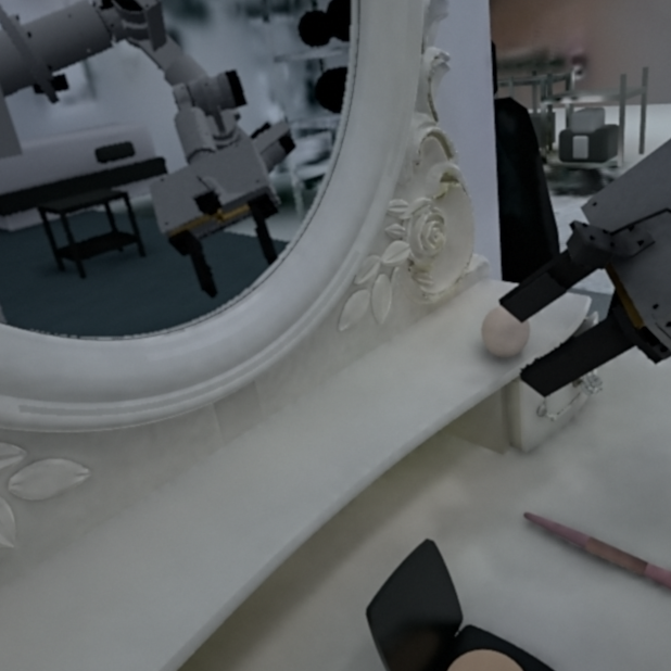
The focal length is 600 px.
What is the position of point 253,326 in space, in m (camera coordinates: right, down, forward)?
(-0.063, -0.008, 0.471)

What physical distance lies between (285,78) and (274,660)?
424mm

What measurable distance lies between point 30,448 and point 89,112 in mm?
209

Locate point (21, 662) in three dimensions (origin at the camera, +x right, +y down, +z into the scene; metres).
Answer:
(-0.165, 0.172, 0.339)

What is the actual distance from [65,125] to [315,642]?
37.3cm

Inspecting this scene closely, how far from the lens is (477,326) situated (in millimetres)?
606

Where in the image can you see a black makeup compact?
(417,647)

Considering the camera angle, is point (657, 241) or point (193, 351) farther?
point (193, 351)

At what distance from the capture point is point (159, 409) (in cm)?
42.0

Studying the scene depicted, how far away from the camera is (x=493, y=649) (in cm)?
38.3

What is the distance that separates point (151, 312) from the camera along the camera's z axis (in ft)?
1.41

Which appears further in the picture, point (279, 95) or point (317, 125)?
point (317, 125)

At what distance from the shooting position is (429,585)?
0.38 meters

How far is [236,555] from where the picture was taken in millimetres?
381

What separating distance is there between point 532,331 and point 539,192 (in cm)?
89.3

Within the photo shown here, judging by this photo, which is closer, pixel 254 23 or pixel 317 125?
pixel 254 23

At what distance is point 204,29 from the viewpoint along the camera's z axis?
410mm

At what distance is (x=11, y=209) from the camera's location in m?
0.35
